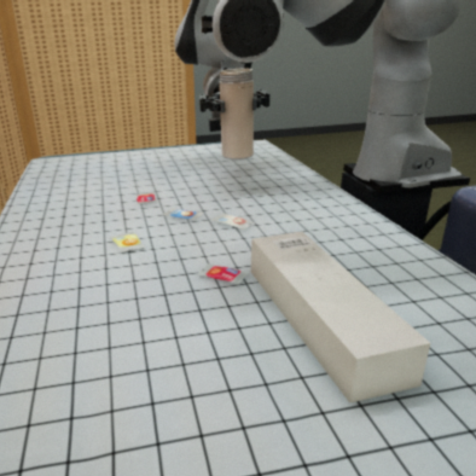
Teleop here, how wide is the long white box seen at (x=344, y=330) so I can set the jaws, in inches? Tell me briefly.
Close to 3.7 inches.

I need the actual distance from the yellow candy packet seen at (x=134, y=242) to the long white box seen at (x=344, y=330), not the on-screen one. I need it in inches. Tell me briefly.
Roughly 15.8 inches.

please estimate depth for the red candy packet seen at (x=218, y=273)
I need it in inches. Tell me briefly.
Its depth is about 25.1 inches.

